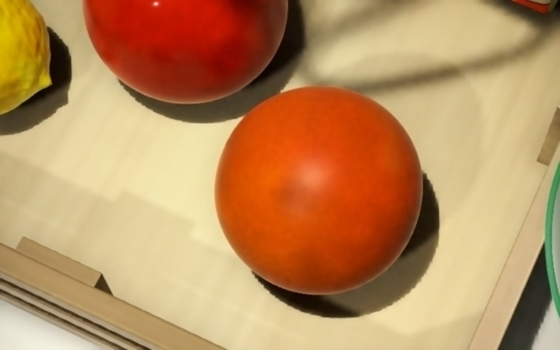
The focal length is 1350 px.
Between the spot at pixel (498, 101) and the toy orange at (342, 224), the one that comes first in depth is the toy orange at (342, 224).
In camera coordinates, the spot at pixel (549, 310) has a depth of forty-nine centimetres.
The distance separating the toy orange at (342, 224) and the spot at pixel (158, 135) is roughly eleven centimetres.
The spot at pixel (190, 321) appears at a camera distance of forty-nine centimetres.
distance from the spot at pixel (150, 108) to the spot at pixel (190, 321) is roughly nine centimetres
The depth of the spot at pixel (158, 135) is fifty-two centimetres.
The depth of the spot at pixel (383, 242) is forty-four centimetres.
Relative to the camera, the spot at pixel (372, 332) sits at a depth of forty-nine centimetres.
